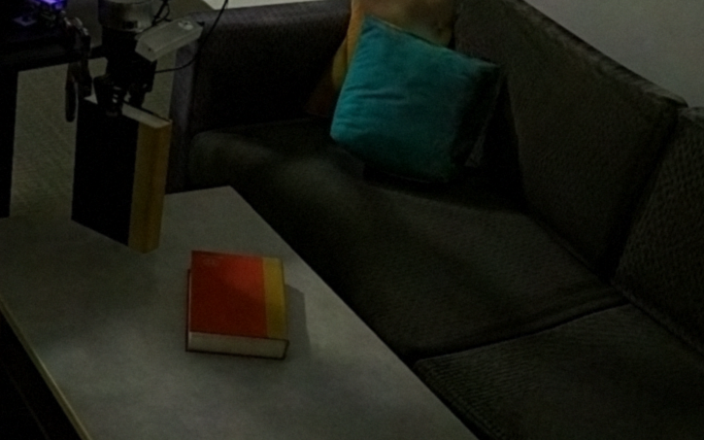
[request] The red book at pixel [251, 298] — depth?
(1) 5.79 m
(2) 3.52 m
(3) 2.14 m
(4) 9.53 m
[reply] 3
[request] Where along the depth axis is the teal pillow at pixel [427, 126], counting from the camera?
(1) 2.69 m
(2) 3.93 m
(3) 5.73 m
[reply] 1
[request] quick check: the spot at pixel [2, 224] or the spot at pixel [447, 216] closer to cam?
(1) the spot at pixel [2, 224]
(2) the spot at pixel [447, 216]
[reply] 1
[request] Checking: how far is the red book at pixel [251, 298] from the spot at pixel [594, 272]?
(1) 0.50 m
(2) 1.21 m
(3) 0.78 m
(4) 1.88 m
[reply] 3
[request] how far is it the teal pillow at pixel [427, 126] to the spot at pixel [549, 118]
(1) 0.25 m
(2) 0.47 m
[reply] 1
